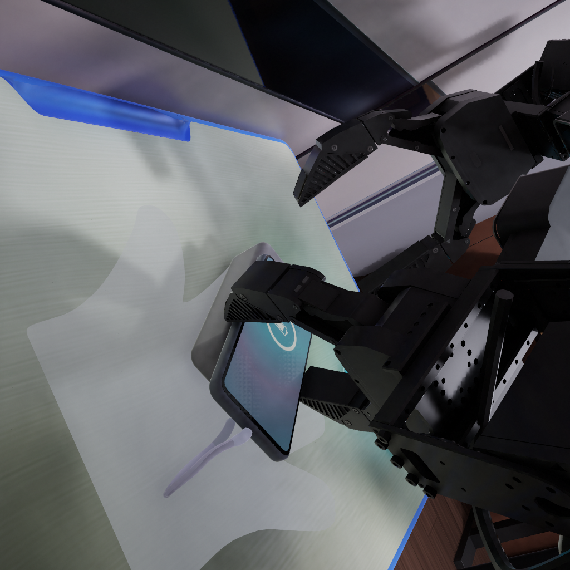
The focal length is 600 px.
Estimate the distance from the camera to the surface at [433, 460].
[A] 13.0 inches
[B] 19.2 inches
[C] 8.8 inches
[C]
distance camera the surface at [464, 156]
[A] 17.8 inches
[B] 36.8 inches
[A]
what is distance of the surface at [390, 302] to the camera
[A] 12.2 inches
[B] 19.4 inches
[A]
